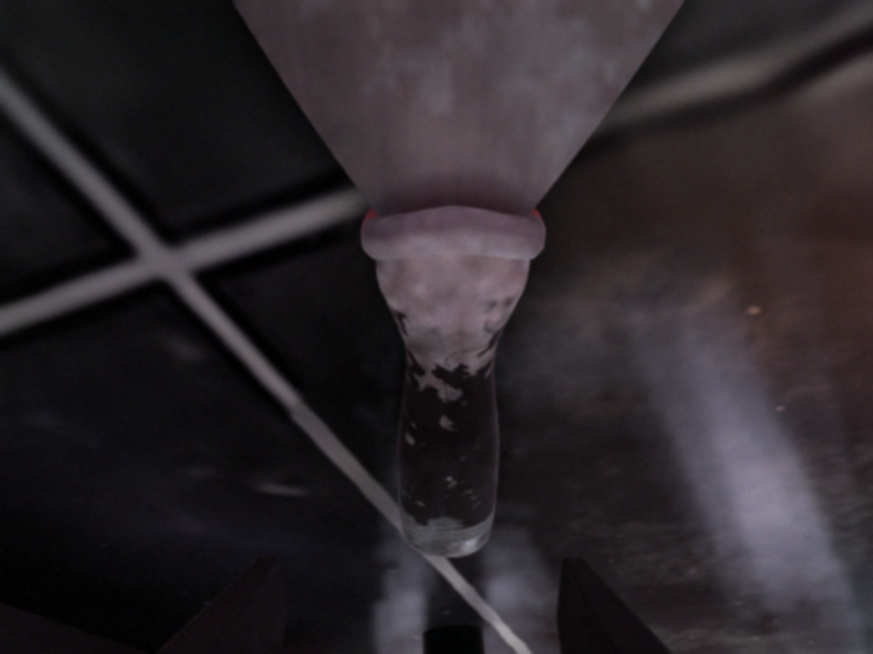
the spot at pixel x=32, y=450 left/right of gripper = left
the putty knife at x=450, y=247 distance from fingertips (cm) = 5.6
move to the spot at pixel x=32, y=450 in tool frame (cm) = left 11.8, down 2.6, forward 7.2
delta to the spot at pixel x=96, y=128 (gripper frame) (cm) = left 5.6, up 6.8, forward 3.5
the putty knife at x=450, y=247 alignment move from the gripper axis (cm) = right 0.5, up 5.1
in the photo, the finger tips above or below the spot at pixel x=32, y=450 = below
